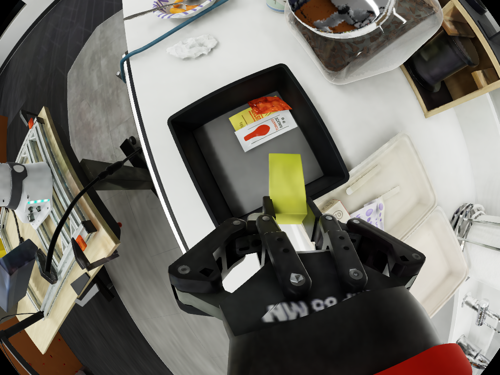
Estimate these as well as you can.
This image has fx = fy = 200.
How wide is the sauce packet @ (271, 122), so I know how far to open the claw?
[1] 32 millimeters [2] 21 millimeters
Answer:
1
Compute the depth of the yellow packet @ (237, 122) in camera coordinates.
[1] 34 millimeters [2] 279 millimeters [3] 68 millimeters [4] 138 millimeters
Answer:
2
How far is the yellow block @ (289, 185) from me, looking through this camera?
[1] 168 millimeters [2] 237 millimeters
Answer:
1
